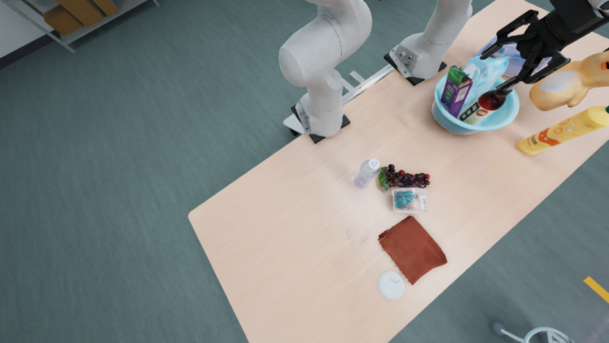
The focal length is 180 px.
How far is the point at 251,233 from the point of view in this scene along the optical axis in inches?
25.81

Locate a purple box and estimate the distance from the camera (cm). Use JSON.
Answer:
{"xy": [455, 98], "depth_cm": 58.2}

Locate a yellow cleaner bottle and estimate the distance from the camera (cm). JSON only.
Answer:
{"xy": [588, 118], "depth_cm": 48.2}

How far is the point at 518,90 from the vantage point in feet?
2.403

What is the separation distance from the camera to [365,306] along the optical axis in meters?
0.554

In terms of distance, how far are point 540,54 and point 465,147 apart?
13.85 inches

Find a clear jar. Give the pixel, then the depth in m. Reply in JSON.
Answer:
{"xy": [404, 202], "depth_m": 0.557}

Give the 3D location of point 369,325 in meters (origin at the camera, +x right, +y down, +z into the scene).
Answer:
(0.191, 0.453, 0.538)

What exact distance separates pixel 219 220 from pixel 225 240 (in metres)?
0.078

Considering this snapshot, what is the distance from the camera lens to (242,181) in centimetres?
72.4

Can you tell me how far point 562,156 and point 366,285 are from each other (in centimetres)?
81.8

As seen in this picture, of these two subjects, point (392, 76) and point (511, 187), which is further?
point (392, 76)

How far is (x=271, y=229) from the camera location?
653 millimetres

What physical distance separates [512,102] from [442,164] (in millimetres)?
300

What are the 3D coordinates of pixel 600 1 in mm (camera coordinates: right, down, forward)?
(451, -258, 278)

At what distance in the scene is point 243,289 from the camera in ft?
1.972

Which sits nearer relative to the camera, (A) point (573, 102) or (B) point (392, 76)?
(A) point (573, 102)

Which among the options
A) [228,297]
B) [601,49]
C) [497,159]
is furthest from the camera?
[601,49]

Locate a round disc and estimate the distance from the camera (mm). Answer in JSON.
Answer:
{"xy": [396, 286], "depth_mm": 560}

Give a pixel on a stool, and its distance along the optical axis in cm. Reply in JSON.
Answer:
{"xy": [499, 331], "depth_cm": 102.7}

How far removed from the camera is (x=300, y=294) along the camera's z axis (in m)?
0.581

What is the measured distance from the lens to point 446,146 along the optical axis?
688mm

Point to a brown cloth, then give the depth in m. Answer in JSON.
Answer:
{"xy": [424, 252], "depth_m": 0.578}
